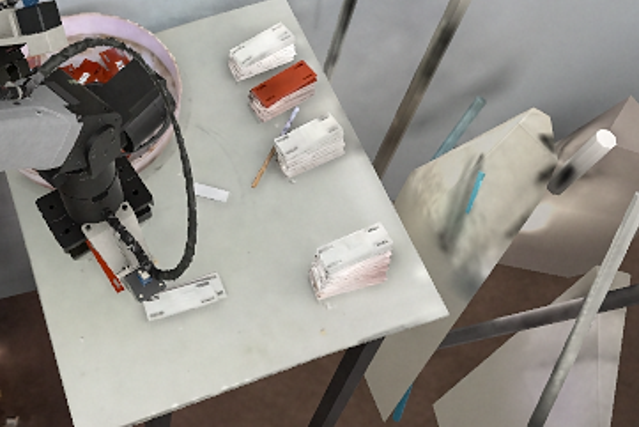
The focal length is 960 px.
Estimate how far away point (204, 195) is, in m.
1.07
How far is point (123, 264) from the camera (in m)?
0.92
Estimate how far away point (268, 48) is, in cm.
112.9
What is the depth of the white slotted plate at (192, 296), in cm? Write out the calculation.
Real size ≈ 7.6 cm
Edges: (145, 310), (215, 290)
Size in the image = √((215 - 145)² + (310 - 290)²) = 73 px
Distance from the camera = focal length × real size / size in the image = 960 × 7.6 / 73 = 99.9 cm
